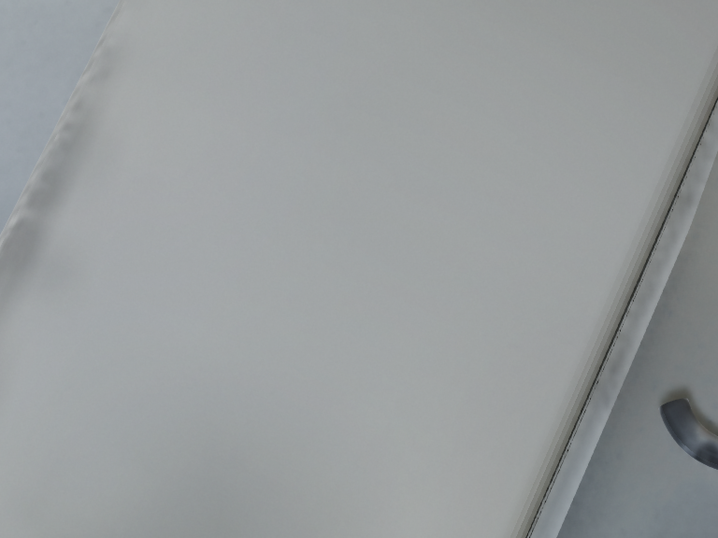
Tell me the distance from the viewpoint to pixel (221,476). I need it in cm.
About 104.5 cm

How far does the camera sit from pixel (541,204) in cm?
About 107.9 cm

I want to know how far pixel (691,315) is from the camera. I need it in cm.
About 148.2 cm

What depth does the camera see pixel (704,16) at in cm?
About 110.2 cm

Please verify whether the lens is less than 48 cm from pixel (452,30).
No

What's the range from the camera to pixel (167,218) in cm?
About 107.2 cm

